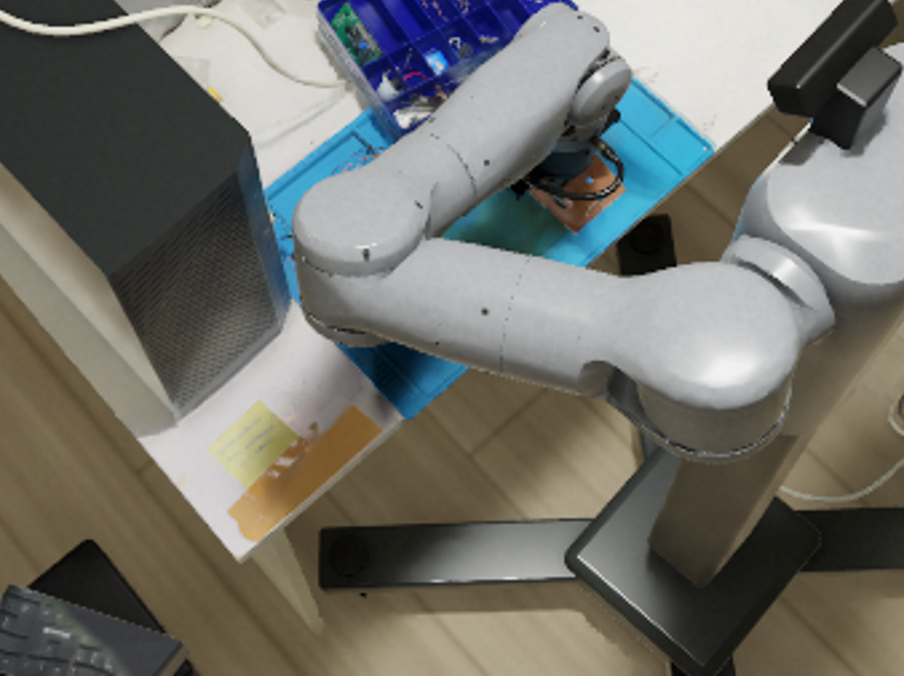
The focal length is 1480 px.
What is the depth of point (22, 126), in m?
1.251
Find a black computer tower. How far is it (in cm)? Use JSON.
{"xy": [153, 158], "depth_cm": 123.5}
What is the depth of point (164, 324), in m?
1.319
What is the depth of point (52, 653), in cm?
161.8
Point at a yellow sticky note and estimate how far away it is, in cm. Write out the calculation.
Position in the image: (266, 428)
Opposite edges: (226, 470), (279, 417)
Apparent span = √((279 − 226)² + (470 − 417)²) = 75 px
Actual span ≈ 7.4 cm
Depth = focal length × actual span ÷ apparent span = 1480 × 7.4 ÷ 75 = 146.0 cm
